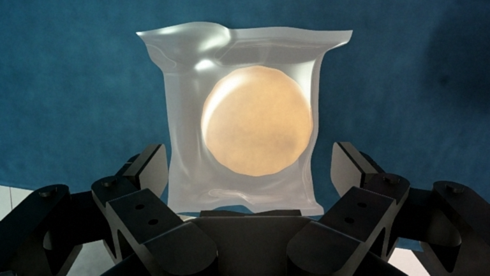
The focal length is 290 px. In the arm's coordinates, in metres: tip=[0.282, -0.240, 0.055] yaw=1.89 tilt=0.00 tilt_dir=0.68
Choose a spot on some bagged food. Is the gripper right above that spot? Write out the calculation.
Bagged food: pixel (239, 78)
Where the gripper would land: (248, 141)
Gap right in the image ≈ -0.005 m
Gap up in the image ≈ 0.037 m
Image right, in the arm's axes = (cos(yaw), sin(yaw)) = (cos(1.89), sin(1.89)) = (-0.314, 0.949)
Image up, in the arm's axes = (-sin(yaw), cos(yaw)) = (-0.949, -0.314)
Move = gap right × image right + gap up × image up = -0.005 × (-0.314, 0.949) + 0.037 × (-0.949, -0.314) = (-0.034, -0.016) m
Target = tip + move = (0.282, -0.240) + (-0.034, -0.016) = (0.248, -0.256) m
Distance to move = √((-0.034)² + (-0.016)²) = 0.038 m
Lined up (within 0.02 m)? 0.038 ≥ 0.02, so no
